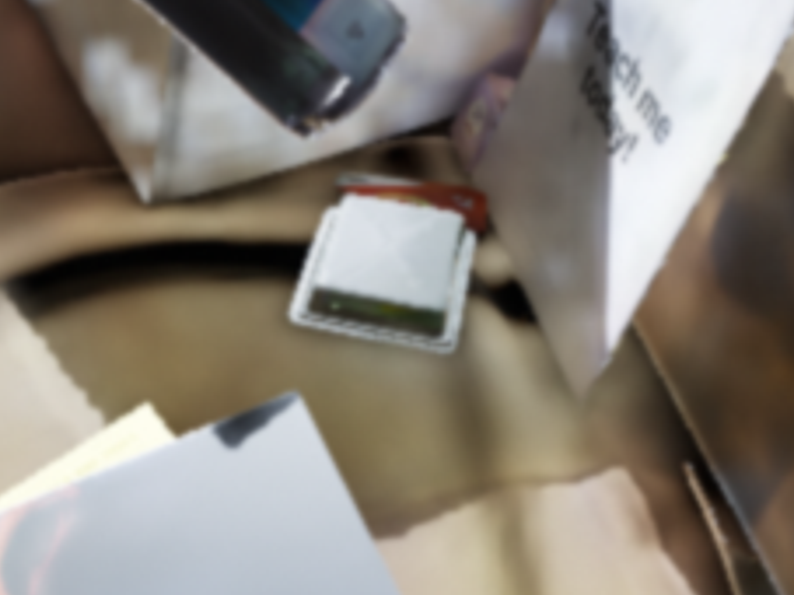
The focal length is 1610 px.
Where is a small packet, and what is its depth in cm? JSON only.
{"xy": [421, 260], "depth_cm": 102.6}
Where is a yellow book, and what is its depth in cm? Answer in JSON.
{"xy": [141, 439], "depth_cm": 87.8}
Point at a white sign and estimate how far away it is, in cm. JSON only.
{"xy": [627, 36], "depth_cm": 100.8}
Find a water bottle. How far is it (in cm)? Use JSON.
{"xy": [271, 50], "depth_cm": 65.9}
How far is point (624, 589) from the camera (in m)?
0.90
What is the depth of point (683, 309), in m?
0.96
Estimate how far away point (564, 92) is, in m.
1.07
